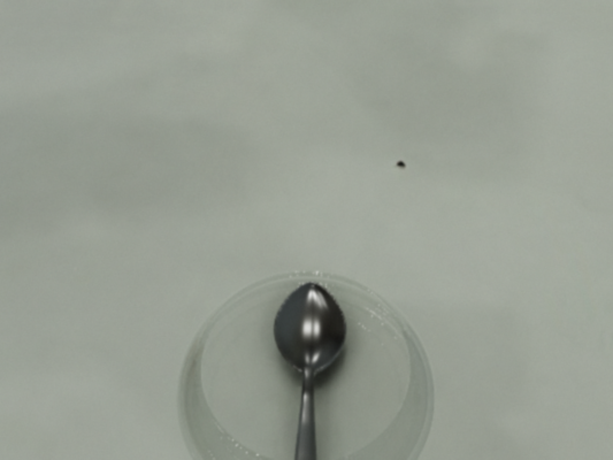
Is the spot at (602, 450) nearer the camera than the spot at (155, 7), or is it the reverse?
The spot at (602, 450).
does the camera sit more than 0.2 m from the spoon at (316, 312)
Yes.
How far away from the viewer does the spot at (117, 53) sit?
0.385 m.
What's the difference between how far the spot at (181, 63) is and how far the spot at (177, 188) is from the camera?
0.056 m.
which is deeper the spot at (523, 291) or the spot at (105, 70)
The spot at (105, 70).
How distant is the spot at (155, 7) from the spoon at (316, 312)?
0.232 m.
